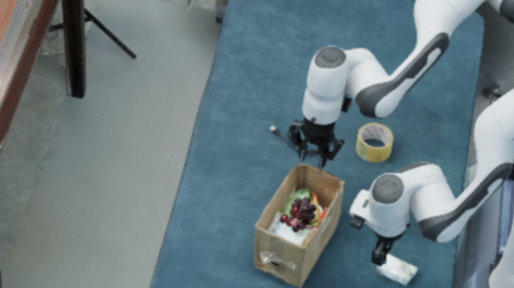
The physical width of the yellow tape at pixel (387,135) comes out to 0.3 feet.
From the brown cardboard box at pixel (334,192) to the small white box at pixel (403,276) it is 0.9 feet.
